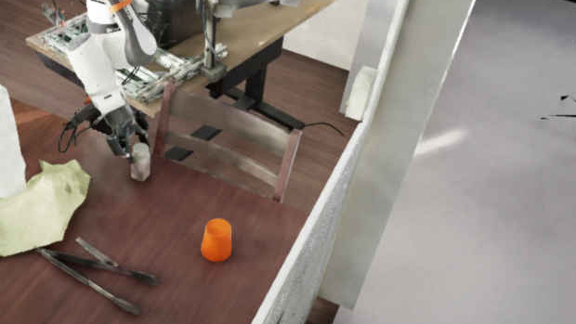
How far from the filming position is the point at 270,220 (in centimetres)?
162.7

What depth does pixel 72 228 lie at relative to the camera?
150.0 cm

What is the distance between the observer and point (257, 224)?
1609mm

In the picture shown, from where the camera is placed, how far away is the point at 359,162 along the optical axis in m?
1.936

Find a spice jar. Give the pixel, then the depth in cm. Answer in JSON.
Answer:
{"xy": [141, 173], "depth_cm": 163.7}

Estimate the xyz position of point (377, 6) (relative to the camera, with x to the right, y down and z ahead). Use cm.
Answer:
(43.6, -76.0, 294.2)

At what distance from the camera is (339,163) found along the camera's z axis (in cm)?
157.6

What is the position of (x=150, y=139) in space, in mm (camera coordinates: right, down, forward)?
(-683, -110, 2958)

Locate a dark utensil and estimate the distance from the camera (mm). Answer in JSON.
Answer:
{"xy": [125, 304], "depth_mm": 1331}

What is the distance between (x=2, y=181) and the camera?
1474mm

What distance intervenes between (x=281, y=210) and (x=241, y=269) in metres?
0.242

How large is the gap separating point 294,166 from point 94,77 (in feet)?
5.283

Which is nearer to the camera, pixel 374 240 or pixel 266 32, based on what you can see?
pixel 374 240

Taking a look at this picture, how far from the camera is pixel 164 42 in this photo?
6.963 feet

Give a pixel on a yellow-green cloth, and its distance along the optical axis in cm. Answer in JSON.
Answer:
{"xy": [7, 217], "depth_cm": 143.1}

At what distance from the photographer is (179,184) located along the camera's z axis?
66.03 inches

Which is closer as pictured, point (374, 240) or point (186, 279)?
point (186, 279)

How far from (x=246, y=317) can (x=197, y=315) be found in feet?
0.371

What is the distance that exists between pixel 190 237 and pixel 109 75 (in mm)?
458

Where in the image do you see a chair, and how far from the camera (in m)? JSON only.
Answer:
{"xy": [248, 131], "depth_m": 1.704}

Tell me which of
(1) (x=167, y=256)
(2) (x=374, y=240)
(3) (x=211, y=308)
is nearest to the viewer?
(3) (x=211, y=308)

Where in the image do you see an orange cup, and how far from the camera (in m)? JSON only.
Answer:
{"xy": [220, 247], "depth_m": 1.466}
